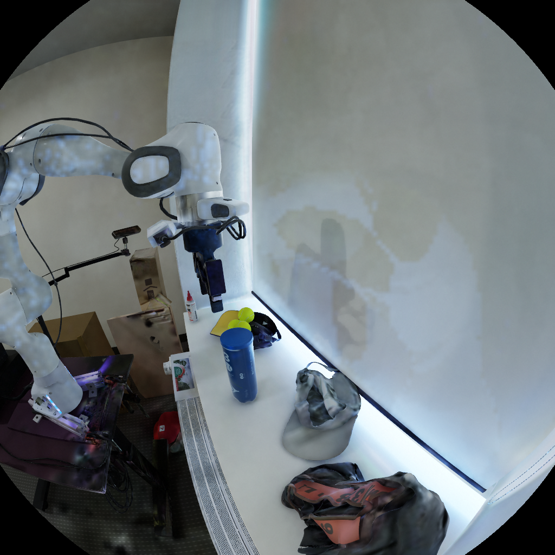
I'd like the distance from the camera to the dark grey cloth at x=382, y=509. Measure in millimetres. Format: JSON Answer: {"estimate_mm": 141}
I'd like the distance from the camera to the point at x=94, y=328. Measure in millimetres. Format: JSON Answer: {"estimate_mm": 1086}
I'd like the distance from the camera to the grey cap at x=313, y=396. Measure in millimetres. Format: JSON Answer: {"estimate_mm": 562}
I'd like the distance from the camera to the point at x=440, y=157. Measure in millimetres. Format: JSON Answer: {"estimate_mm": 259}
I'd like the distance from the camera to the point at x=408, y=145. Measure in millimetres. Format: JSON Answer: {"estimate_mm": 304}
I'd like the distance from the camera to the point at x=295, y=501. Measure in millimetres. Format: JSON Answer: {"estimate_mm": 290}
